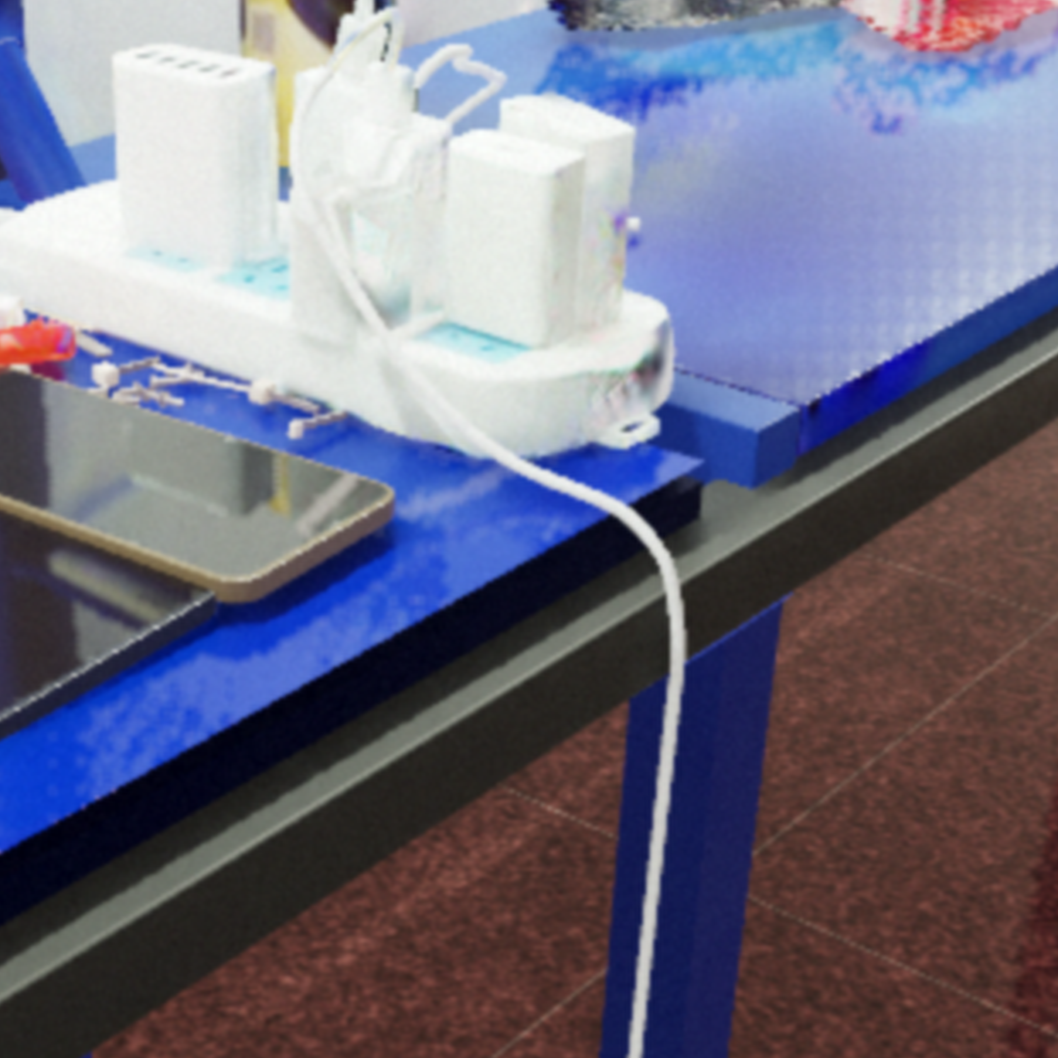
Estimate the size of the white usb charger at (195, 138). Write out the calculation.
True span ≈ 6.9 cm
Edge pixels: (192, 47), (199, 257)
Span in the image = √((199 − 192)² + (257 − 47)²) = 210 px
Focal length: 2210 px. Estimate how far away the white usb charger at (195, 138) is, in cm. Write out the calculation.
Distance = focal length × true span ÷ span in the image = 2210 × 6.9 ÷ 210 = 72.6 cm
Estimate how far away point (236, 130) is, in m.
0.708
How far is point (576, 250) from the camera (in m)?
0.663
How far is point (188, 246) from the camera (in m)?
0.741
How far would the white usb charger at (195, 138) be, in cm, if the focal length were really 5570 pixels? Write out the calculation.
Distance = focal length × true span ÷ span in the image = 5570 × 6.9 ÷ 210 = 183.0 cm
